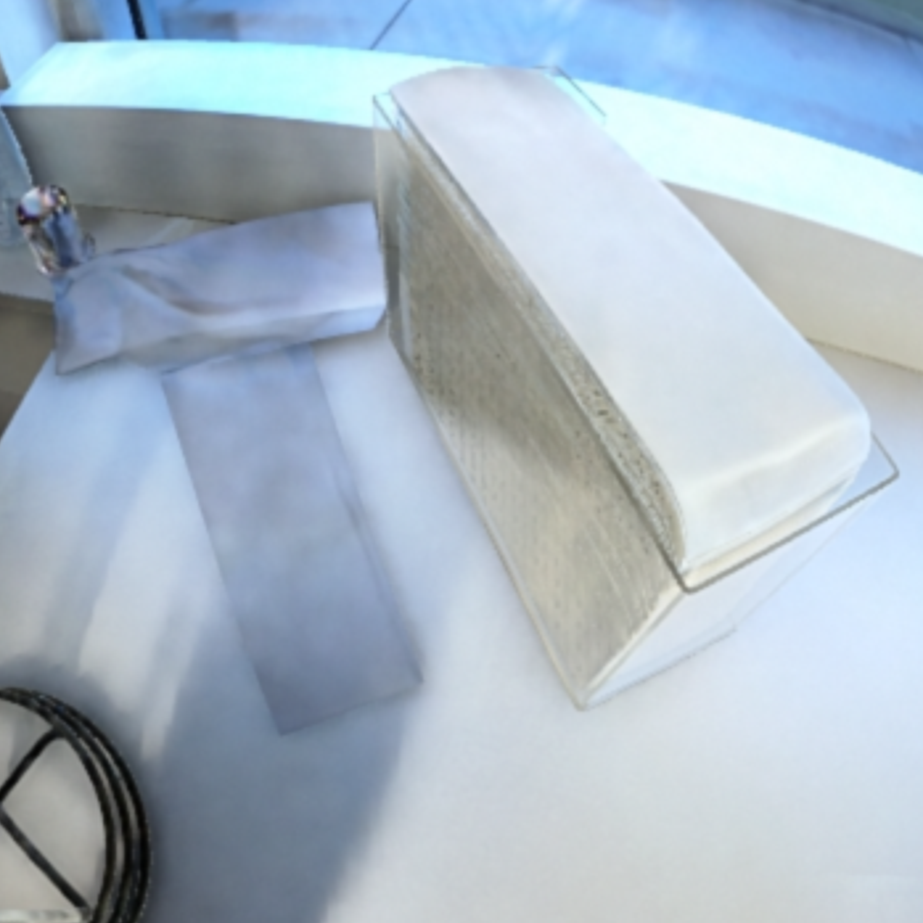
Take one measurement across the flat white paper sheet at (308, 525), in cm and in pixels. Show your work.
Physical span ≈ 8.5 cm
Opposite edges: (216, 557), (363, 507)
Span in pixels = √((363 − 216)² + (557 − 507)²) = 155 px
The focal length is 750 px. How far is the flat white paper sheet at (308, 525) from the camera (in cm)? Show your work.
Depth = focal length × physical span ÷ span in pixels = 750 × 8.5 ÷ 155 = 41.1 cm
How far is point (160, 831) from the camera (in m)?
0.315
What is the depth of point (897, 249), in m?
0.391
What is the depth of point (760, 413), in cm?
22.1
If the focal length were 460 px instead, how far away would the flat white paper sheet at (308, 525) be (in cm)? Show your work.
Depth = focal length × physical span ÷ span in pixels = 460 × 8.5 ÷ 155 = 25.2 cm
